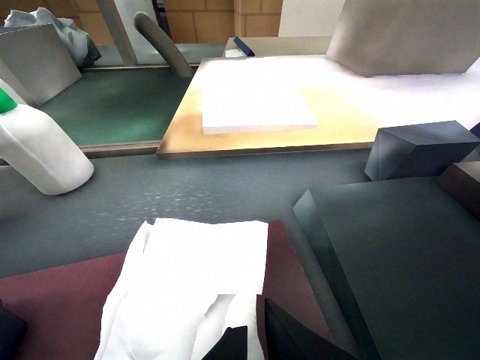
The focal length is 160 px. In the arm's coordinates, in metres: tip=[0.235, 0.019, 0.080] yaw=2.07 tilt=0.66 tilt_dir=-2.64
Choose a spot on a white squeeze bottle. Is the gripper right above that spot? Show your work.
White squeeze bottle: at (42, 166)
Going straight down, the gripper lands at: (250, 315)
Gap right in the image ≈ -0.222 m
Gap up in the image ≈ 0.123 m
Image right, in the arm's axes = (cos(yaw), sin(yaw)) = (cos(2.07), sin(2.07)) = (-0.479, 0.878)
Image up, in the arm's axes = (-sin(yaw), cos(yaw)) = (-0.878, -0.479)
Move = gap right × image right + gap up × image up = -0.222 × (-0.479, 0.878) + 0.123 × (-0.878, -0.479) = (-0.002, -0.254) m
New position = tip + move = (0.235, 0.019) + (-0.002, -0.254) = (0.233, -0.235) m
Distance to move = √((-0.002)² + (-0.254)²) = 0.254 m
Lined up (within 0.02 m)? 0.254 ≥ 0.02, so no
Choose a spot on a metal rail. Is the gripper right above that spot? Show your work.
Metal rail: at (138, 146)
Going straight down, the gripper lands at: (250, 315)
Gap right in the image ≈ -0.167 m
Gap up in the image ≈ 0.201 m
Image right, in the arm's axes = (cos(yaw), sin(yaw)) = (cos(2.07), sin(2.07)) = (-0.479, 0.878)
Image up, in the arm's axes = (-sin(yaw), cos(yaw)) = (-0.878, -0.479)
Move = gap right × image right + gap up × image up = -0.167 × (-0.479, 0.878) + 0.201 × (-0.878, -0.479) = (-0.096, -0.243) m
New position = tip + move = (0.235, 0.019) + (-0.096, -0.243) = (0.139, -0.224) m
Distance to move = √((-0.096)² + (-0.243)²) = 0.261 m
Lined up (within 0.02 m)? 0.261 ≥ 0.02, so no
